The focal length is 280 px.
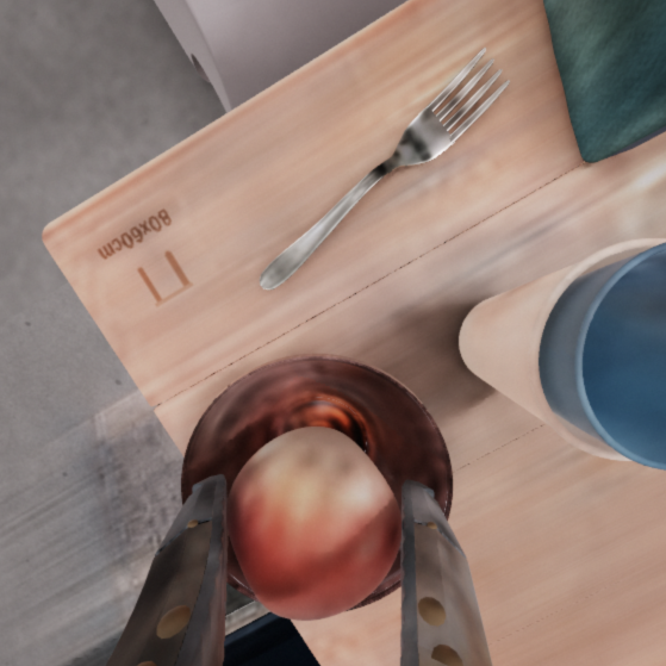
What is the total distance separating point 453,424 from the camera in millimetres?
205

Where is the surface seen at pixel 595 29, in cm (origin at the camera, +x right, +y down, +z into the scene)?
(14.9, -17.2, 17.5)

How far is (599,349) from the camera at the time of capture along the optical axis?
6.27 inches

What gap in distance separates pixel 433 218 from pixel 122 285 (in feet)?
0.730

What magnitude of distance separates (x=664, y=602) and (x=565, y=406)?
11.05 inches

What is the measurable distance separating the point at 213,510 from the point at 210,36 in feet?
1.761

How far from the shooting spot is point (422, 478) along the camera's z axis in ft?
0.537

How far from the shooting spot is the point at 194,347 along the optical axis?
7.70 inches

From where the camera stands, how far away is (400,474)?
0.580ft

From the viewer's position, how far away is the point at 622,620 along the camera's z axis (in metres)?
0.217

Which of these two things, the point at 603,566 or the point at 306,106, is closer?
the point at 306,106

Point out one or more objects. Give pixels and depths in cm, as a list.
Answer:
- round fruit (311, 552): 9.4 cm
- metal fork (425, 136): 19.3 cm

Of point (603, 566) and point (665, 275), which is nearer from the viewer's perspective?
point (665, 275)

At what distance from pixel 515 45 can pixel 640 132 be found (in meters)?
0.095

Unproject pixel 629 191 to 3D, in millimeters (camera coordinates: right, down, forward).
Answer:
(202, -95, 202)

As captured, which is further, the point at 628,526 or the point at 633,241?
the point at 628,526

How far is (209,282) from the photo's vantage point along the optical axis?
0.194 m

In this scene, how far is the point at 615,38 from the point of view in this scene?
16.8 centimetres
